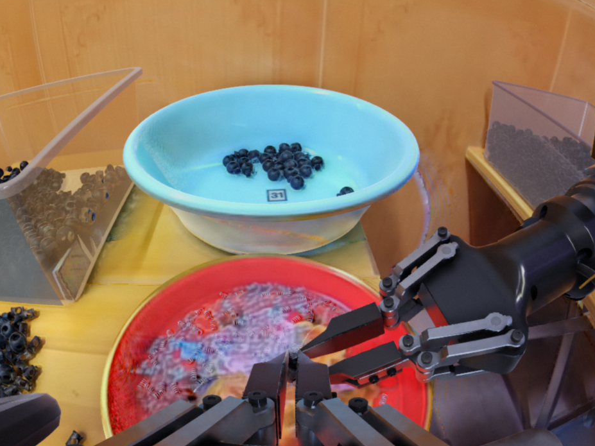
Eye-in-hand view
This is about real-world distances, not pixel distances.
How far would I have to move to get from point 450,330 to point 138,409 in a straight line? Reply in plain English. The direct distance between point 450,330 and point 138,409 works out to 209 mm.
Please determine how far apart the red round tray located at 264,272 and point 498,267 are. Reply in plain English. distance from the red round tray located at 264,272 to point 498,267 is roughly 189 mm
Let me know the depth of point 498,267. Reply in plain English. The z-distance from the camera to point 498,267 is 165 mm.
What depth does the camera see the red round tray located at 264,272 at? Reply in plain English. The camera sees the red round tray located at 264,272 at a depth of 292 mm.
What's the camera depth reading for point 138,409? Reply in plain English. In camera coordinates, point 138,409 has a depth of 199 mm.
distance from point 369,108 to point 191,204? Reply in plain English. The 3D distance between point 369,108 and point 191,204 comes to 278 mm.
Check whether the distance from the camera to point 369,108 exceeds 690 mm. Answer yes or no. no
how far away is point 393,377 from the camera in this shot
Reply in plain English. The picture puts point 393,377 at a depth of 229 mm.
